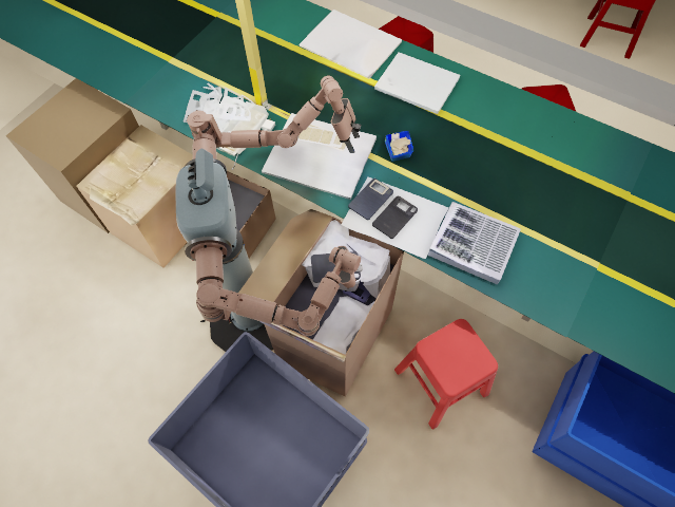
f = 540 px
Along the camera's viewing axis, the white rectangular slab at pixel (402, 71) is 2.86 m out.
Along the camera's viewing axis, the grey-blue crate at pixel (230, 429) is 2.48 m out.
Along the camera's viewing axis, the white sheet at pixel (422, 228) is 2.43 m out.
Along the camera's viewing axis, the cardboard box at pixel (131, 184) is 2.88 m out.
Along the camera's viewing axis, the red plastic stool at pixel (455, 357) is 2.43 m out.
Along the camera's viewing axis, the navy blue phone case at pixel (364, 200) is 2.49 m out.
The depth of pixel (141, 298) is 3.07 m.
The estimated distance from the white rectangular slab at pixel (402, 71) to the white sheet at pixel (422, 228) is 0.96 m.
